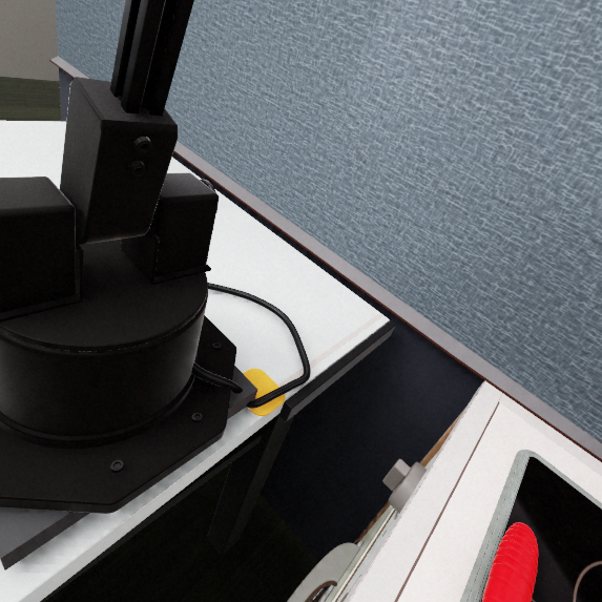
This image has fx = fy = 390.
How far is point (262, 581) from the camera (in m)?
0.617
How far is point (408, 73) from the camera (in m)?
0.340
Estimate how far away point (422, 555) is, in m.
0.220
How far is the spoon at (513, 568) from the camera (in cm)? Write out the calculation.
Real size ≈ 2.4 cm
Endpoints: (492, 563), (536, 574)
Size in the image = √((536 - 492)² + (574 - 563)²) = 45 px
Distance from the camera = focal length · real size / size in the image = 390 · 2.4 / 45 = 20.8 cm
